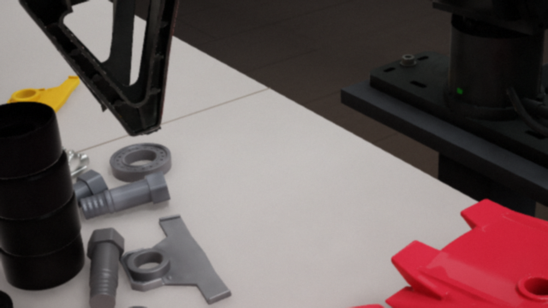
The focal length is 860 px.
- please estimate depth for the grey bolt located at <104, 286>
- 44.3 cm or so.
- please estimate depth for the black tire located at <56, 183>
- 44.1 cm or so.
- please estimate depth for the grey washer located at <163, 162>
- 56.6 cm or so.
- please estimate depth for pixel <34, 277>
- 45.7 cm or so.
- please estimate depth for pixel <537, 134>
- 56.0 cm or so.
